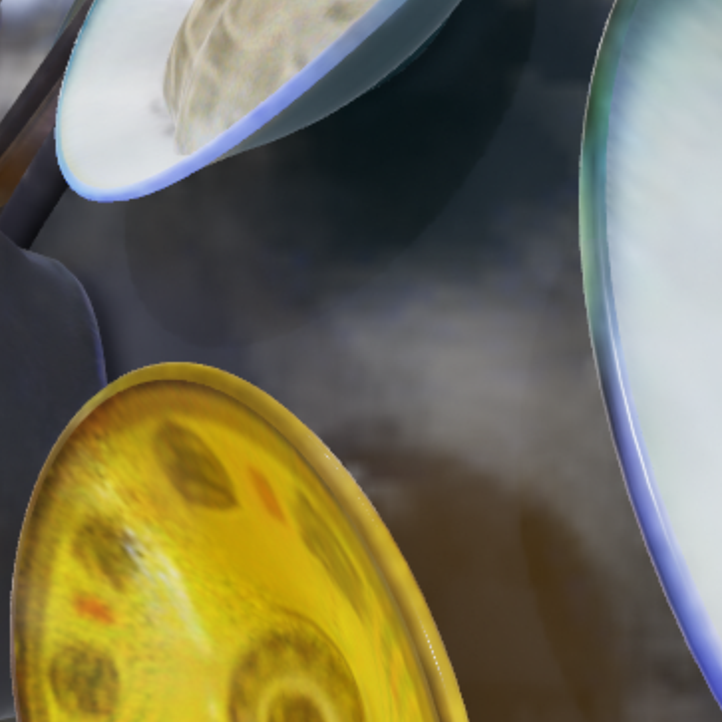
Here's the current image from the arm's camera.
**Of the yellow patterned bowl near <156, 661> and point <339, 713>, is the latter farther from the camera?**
No

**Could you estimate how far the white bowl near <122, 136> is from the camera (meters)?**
Along the camera's viewing axis, the white bowl near <122, 136> is 0.240 m out.

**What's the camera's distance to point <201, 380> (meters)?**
The distance between the lens and point <201, 380> is 0.145 m.

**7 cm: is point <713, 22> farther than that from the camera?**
Yes

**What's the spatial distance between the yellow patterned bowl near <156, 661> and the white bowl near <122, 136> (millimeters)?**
The yellow patterned bowl near <156, 661> and the white bowl near <122, 136> are 209 mm apart.

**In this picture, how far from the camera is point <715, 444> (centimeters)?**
Looking through the camera, point <715, 444> is about 8.0 cm away.

